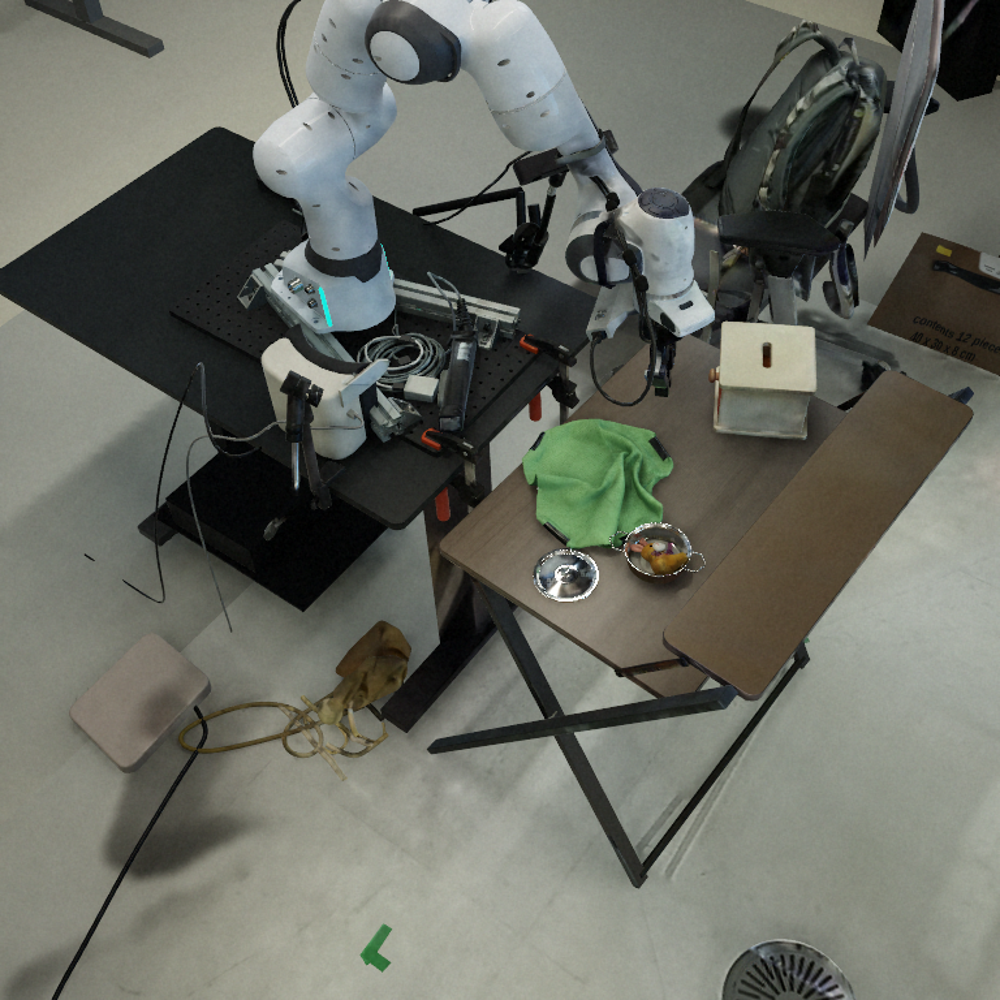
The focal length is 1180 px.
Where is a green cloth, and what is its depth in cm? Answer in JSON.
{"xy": [573, 470], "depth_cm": 188.1}
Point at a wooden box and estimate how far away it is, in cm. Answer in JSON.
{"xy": [787, 396], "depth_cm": 184.9}
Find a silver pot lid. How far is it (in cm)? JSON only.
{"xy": [567, 574], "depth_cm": 174.0}
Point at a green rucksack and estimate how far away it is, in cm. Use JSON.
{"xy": [810, 133], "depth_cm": 234.8}
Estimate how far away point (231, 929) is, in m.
2.138
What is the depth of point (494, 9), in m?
1.440
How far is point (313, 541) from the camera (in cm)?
257.1
